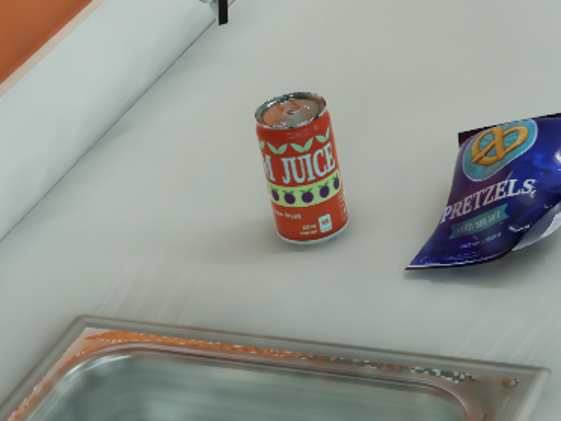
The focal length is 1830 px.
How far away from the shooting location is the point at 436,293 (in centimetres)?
130.2

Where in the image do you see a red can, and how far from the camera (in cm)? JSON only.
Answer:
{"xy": [320, 199], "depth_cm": 136.7}

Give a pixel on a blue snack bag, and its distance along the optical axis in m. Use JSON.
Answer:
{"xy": [505, 169], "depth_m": 1.308}

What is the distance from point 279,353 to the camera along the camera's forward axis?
126.8 cm

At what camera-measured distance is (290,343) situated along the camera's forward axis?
1.28 metres

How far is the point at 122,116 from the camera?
163.5cm

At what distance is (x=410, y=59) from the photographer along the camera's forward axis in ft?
5.34

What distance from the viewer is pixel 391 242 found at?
1.37 meters

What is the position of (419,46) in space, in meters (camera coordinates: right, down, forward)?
(0.124, -0.147, 1.649)

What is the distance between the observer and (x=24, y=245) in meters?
1.47

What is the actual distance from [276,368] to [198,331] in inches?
3.05

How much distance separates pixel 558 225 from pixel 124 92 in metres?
0.49

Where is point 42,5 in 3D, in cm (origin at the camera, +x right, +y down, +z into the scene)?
(-20.0, -17.3, 153.9)

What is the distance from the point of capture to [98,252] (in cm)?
143.6
